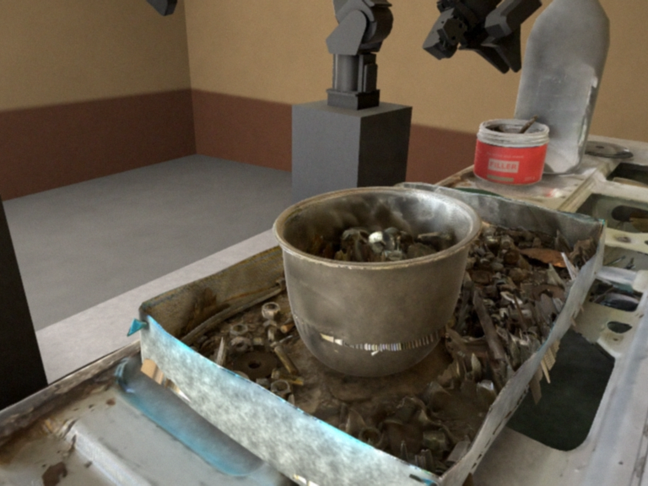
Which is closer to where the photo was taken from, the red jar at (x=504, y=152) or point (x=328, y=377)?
Point (x=328, y=377), by the look of it.
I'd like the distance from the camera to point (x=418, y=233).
Estimated at 39.7 centimeters.
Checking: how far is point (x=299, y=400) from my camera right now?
33.7 centimeters from the camera.
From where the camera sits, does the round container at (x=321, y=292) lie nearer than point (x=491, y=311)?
yes
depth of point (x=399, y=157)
Somewhere near 85.4 centimeters.
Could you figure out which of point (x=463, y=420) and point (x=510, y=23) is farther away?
I think point (x=510, y=23).
